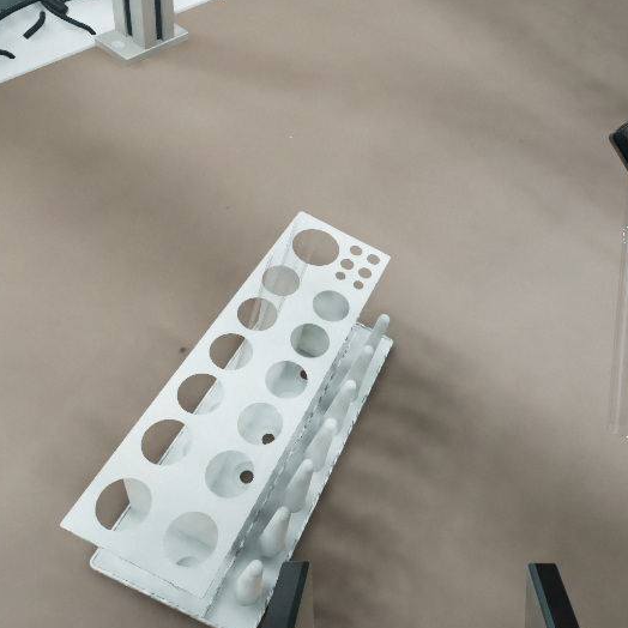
the white test tube rack near (187,519) depth from viewpoint:
34 centimeters
the spot at pixel (239,137) depth from viewpoint:
57 centimeters
the spot at pixel (34,506) depth from viewpoint:
37 centimeters
the spot at pixel (113,617) depth from viewpoint:
35 centimeters
the spot at pixel (369,283) depth from viewpoint:
38 centimeters
the spot at pixel (96,61) depth from viewpoint:
59 centimeters
